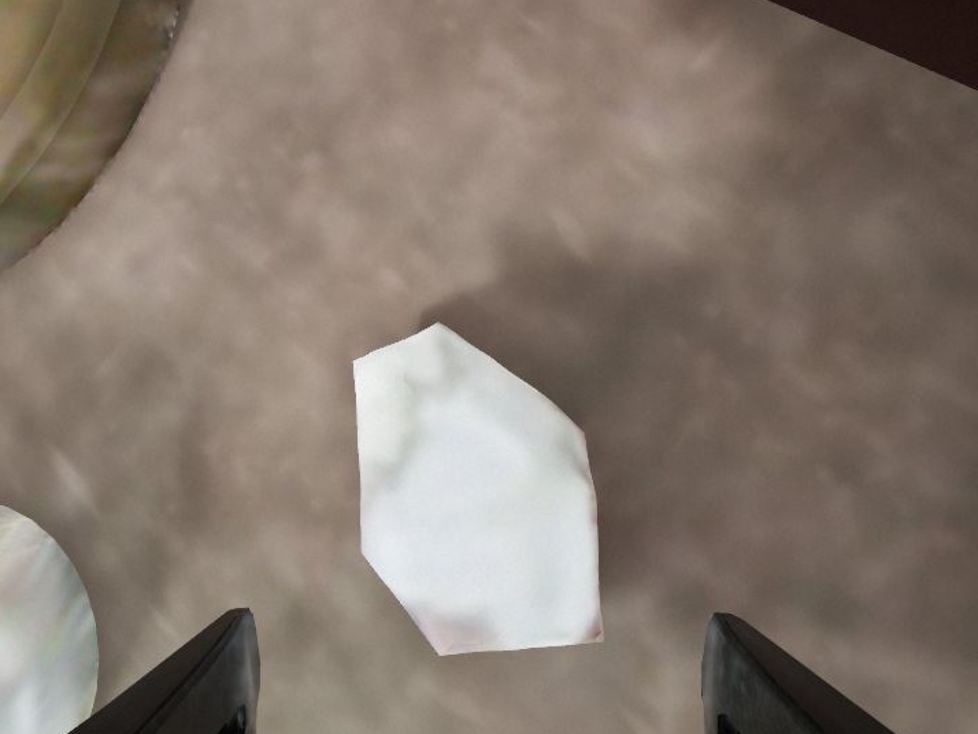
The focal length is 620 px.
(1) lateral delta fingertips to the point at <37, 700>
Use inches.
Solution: 3.6 in to the left.
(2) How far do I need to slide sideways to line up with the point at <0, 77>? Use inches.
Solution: 4.1 in to the left.
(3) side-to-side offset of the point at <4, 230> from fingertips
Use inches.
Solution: 4.4 in to the left.
